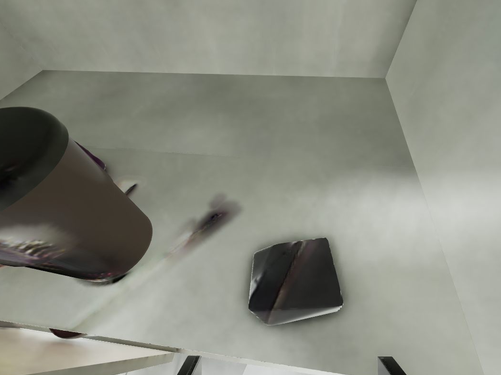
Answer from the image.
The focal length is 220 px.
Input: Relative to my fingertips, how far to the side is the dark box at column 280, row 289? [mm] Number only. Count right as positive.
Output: -1
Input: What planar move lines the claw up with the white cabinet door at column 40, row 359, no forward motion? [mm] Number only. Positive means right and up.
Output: -260, -85
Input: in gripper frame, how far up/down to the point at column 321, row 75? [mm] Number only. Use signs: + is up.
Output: 328
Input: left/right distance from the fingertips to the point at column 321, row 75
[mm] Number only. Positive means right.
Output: 88
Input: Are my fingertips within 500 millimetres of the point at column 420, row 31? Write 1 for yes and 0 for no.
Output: 1
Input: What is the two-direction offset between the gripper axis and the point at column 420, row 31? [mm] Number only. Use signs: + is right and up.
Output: 193, 315
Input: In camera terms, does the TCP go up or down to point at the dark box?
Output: up
